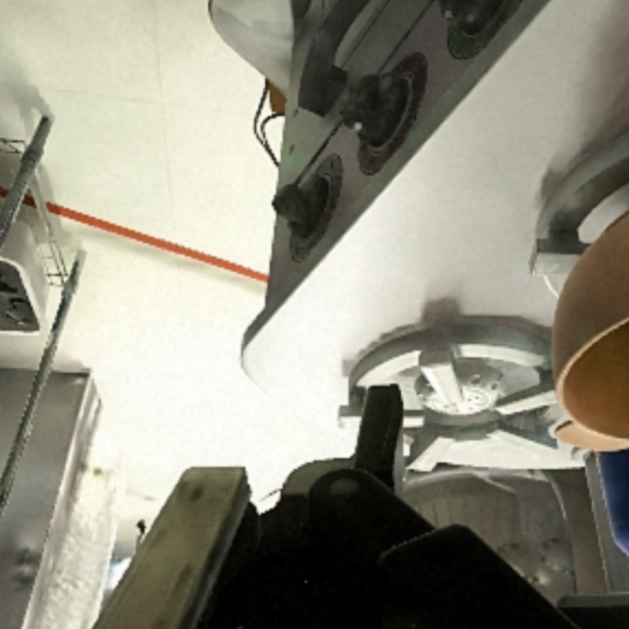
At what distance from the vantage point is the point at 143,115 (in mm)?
1487

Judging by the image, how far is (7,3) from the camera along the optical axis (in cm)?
128.5

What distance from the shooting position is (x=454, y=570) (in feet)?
0.29

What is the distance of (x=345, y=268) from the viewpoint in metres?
0.34

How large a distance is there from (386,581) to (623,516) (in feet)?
1.01

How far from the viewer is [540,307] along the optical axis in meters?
0.36

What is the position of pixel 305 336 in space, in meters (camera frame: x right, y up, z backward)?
(-0.002, -0.010, -0.390)

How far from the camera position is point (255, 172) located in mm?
1608

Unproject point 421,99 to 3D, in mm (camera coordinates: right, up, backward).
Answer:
(46, 90, -293)

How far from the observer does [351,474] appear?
0.12 meters

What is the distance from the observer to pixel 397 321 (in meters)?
0.37

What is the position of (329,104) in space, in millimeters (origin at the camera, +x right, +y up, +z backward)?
(10, 118, -399)

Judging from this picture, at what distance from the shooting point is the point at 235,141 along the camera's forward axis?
1.53 meters
